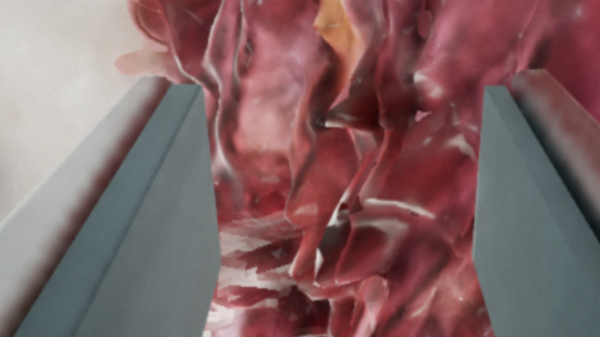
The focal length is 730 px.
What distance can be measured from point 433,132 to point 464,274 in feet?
0.074

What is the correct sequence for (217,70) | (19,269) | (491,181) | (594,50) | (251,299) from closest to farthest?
(19,269) → (491,181) → (594,50) → (217,70) → (251,299)

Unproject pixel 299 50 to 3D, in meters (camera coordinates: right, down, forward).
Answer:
(0.000, -0.020, 0.125)

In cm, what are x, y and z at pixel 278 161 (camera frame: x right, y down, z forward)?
(-0.4, -0.1, 12.9)

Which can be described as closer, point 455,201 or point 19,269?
point 19,269

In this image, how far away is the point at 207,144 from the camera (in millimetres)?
75

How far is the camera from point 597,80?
9.7 cm

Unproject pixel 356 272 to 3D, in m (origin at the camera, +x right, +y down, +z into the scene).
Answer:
(0.009, 0.016, 0.111)

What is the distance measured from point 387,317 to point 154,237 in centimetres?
6.7

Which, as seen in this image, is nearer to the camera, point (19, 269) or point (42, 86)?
point (19, 269)

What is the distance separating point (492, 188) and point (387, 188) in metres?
0.029

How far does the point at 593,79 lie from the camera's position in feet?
0.318

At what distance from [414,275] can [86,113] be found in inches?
3.07

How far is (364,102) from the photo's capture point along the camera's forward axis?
99mm

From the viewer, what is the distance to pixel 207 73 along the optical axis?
137 mm

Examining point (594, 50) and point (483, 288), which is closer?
point (483, 288)

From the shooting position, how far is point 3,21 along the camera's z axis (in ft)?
0.470

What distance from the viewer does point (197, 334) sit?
68 mm

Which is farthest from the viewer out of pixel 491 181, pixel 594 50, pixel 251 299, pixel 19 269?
pixel 251 299

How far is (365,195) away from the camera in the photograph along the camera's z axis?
3.80 inches

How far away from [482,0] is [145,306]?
0.203 ft

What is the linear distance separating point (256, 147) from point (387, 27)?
34 millimetres

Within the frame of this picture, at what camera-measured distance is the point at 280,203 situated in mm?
135
